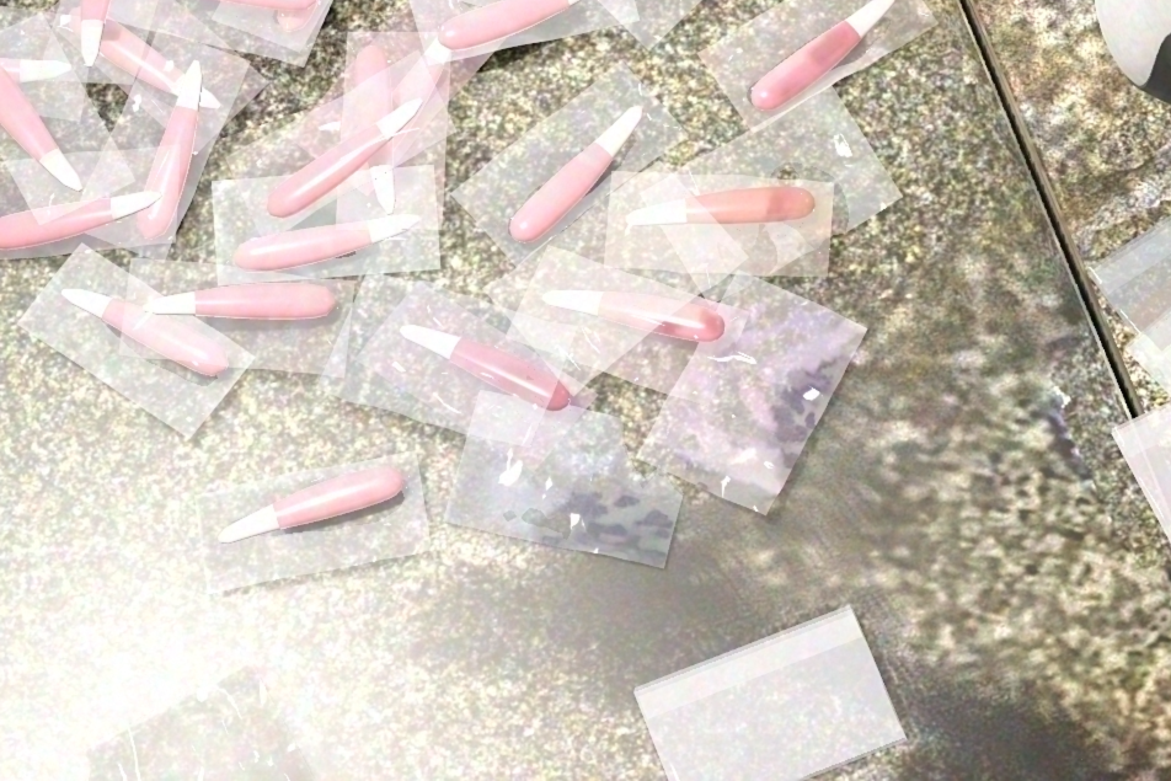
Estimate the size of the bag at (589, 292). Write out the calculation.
Real size ≈ 11.4 cm
Opposite edges: (528, 341), (697, 210)
Apparent size = √((697 - 528)² + (341 - 210)²) = 214 px
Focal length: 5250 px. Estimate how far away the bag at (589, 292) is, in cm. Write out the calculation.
Depth = focal length × real size / apparent size = 5250 × 11.4 / 214 = 279.7 cm
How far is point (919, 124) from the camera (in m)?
2.796
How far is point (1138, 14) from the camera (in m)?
2.465
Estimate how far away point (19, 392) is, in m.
2.762
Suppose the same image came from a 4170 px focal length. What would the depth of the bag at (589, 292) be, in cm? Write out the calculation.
Depth = focal length × real size / apparent size = 4170 × 11.4 / 214 = 222.1 cm
